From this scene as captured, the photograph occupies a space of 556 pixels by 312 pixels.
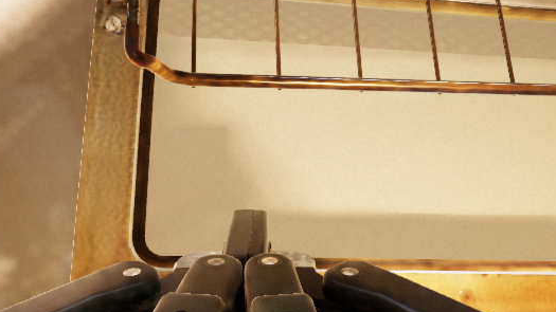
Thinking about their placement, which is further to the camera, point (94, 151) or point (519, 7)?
point (519, 7)

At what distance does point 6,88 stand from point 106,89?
10.4 cm

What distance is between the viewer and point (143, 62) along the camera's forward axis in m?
0.150

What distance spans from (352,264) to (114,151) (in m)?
0.145

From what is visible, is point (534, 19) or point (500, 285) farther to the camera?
point (534, 19)

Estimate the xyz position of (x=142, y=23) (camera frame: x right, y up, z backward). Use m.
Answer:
(-0.064, 0.063, -0.254)

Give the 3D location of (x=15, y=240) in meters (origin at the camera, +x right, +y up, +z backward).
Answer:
(-0.142, -0.046, -0.294)

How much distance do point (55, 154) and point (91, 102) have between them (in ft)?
0.268

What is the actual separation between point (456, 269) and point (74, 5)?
0.866ft

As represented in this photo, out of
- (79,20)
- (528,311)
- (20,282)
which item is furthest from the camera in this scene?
(79,20)

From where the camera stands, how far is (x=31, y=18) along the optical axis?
1.060 ft

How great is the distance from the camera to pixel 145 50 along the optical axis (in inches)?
9.95

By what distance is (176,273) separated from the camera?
13.3cm

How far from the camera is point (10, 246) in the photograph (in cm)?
29.2

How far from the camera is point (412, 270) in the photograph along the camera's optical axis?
0.248 m

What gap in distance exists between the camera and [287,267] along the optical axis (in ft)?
0.411

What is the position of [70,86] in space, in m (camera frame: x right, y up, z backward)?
(-0.122, 0.041, -0.317)

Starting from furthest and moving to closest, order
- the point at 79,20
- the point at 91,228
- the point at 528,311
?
the point at 79,20
the point at 528,311
the point at 91,228

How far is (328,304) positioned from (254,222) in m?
0.044

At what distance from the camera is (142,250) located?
23.2cm

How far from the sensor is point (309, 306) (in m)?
0.102

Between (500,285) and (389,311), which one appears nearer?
(389,311)

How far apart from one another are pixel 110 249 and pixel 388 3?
0.598ft
